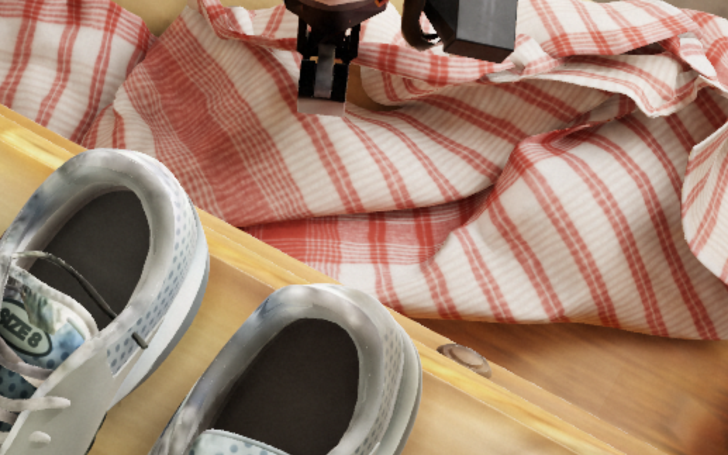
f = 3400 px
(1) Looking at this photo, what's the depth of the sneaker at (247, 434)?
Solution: 5.0 ft
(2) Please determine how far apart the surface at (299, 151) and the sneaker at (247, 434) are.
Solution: 1.5 ft
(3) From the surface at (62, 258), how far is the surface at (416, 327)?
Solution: 0.6 ft
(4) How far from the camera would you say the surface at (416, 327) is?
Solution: 5.3 ft
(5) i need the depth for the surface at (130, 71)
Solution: 6.6 ft
